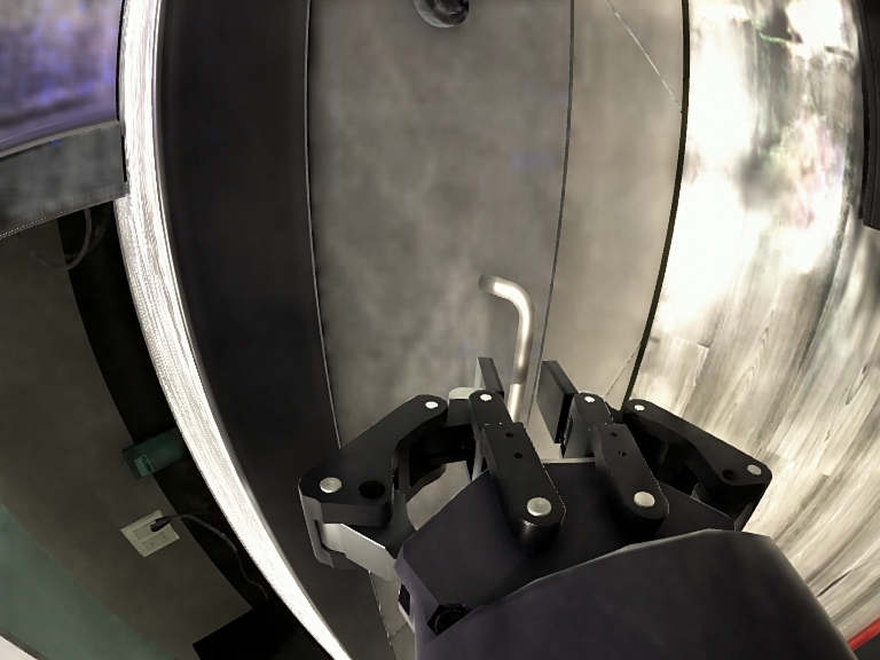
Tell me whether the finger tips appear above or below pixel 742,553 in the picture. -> Above.
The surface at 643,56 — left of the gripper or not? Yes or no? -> No.
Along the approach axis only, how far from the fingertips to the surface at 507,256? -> 2.9 cm.
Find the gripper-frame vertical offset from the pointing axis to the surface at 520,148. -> Up: 10.7 cm.
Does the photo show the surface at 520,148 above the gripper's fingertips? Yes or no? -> Yes.
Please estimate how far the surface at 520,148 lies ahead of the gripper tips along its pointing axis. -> 2.4 cm.
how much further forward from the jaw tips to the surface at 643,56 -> 19.5 cm.
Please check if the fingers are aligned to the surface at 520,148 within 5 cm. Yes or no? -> No.
